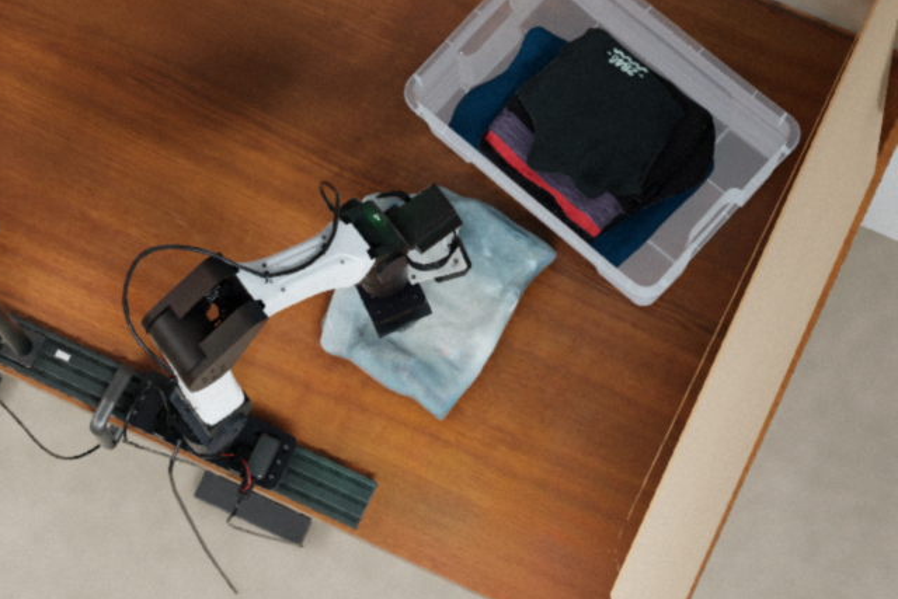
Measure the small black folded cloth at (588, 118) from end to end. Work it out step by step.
Physical size: about 17.2 cm
Edge pixels: (541, 71), (645, 175)
Size in the image = sqrt((645 - 541)^2 + (175 - 71)^2) = 147 px
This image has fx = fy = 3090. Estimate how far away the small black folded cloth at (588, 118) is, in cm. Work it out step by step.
Depth = focal length * physical size / size in the image = 3090 * 17.2 / 147 = 361.6 cm
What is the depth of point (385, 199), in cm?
365.4
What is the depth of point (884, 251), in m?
4.365
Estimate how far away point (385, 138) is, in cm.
373.1
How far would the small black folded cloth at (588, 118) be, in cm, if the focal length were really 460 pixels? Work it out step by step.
Depth = focal length * physical size / size in the image = 460 * 17.2 / 147 = 53.8 cm
